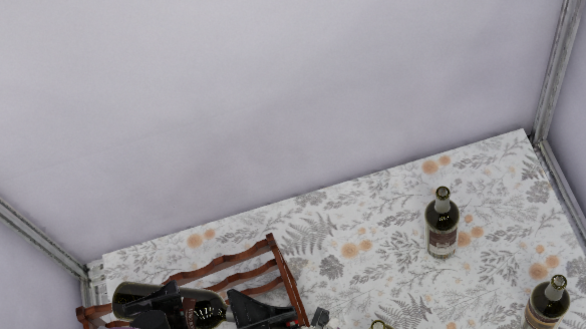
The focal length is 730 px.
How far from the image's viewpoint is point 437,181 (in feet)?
5.84

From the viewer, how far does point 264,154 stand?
164.8 centimetres

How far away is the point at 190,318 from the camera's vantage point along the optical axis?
128.7 centimetres

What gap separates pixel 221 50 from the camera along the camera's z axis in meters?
1.30

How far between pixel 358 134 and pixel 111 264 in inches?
27.53

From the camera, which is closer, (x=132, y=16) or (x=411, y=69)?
(x=132, y=16)

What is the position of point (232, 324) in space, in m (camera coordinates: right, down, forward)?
(-0.142, 0.374, 1.697)

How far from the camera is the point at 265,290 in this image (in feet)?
5.58

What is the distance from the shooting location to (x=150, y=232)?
5.982 feet

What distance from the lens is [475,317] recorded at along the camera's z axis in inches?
63.43

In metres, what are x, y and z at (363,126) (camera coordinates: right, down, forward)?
(0.161, -0.086, 1.656)

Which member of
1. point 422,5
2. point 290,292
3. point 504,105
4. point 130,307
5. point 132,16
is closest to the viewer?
point 132,16

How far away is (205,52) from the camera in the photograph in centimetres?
129.3

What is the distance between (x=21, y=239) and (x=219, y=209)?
0.47 meters

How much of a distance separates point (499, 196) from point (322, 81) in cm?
56.6

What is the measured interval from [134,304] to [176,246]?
56.6 cm

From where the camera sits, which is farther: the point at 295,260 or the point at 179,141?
the point at 295,260
